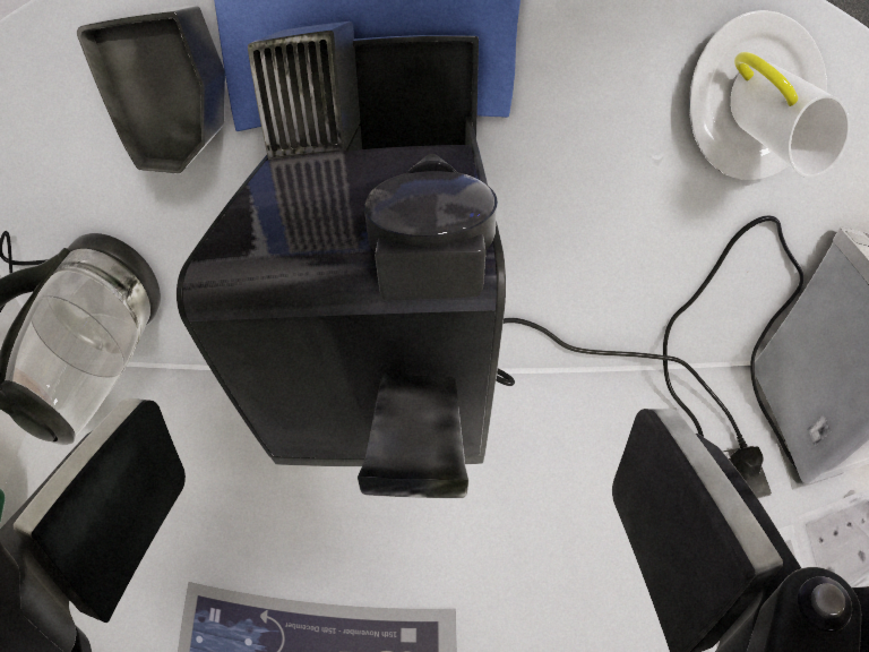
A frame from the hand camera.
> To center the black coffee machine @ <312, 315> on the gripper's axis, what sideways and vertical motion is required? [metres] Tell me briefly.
You'd move 0.049 m to the left and 0.028 m down.
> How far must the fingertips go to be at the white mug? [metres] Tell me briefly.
The fingertips are 0.392 m from the white mug.
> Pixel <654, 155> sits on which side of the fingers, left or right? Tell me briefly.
Right, no doubt.
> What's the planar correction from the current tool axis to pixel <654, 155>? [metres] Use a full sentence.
Move the gripper 0.233 m to the right and 0.052 m up.
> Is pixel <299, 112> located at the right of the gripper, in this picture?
nope
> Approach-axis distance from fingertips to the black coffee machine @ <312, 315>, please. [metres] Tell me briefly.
The black coffee machine @ <312, 315> is 0.117 m ahead.
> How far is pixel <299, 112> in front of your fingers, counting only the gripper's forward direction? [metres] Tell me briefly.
Approx. 0.253 m.
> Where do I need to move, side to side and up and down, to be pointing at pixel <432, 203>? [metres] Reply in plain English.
0.008 m to the right and 0.023 m up, then it's aligned.
